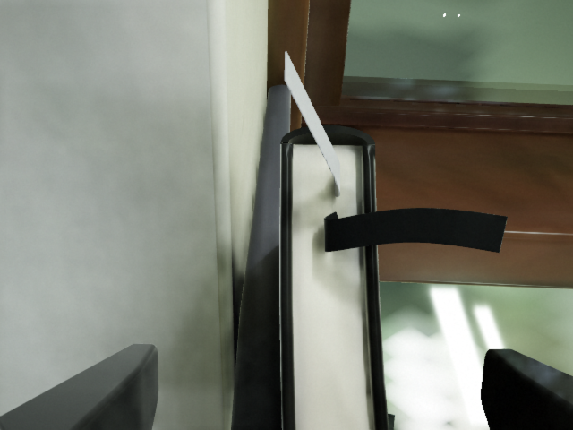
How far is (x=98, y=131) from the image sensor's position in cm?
11.3

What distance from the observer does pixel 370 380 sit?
0.096 m

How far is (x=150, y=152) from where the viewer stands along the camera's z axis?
115mm

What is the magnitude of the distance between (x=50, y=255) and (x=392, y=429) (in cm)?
25.5

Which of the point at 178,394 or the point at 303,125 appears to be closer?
the point at 178,394

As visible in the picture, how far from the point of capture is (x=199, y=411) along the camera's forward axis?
0.515ft

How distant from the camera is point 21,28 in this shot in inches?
4.05

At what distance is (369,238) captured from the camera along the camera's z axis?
0.306 feet

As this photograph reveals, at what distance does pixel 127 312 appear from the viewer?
13.8cm

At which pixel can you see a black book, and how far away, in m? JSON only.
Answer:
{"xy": [340, 261], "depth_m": 0.102}

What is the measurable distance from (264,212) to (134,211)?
0.061 m

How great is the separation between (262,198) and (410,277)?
0.103 metres

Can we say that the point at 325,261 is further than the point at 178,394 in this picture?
No

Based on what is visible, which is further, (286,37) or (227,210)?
(286,37)

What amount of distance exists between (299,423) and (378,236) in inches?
1.22

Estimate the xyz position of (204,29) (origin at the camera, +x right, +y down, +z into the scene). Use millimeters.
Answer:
(-13, -31, 102)

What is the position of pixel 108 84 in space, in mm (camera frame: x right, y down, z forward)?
(-31, -23, 108)

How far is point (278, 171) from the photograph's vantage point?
197 mm
